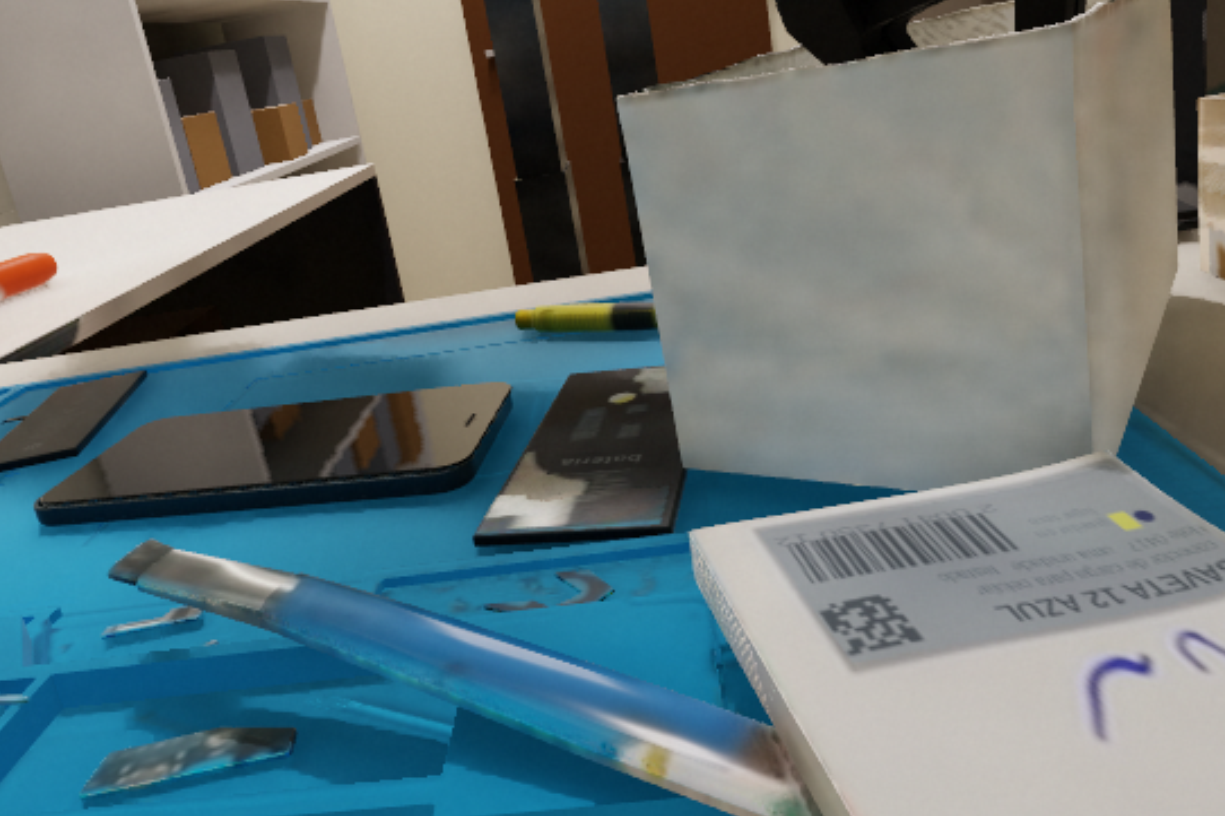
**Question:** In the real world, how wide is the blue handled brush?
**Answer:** 1.3 cm.

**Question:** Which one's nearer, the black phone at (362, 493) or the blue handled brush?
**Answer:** The blue handled brush.

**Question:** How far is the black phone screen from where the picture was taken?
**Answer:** 30.1 cm.

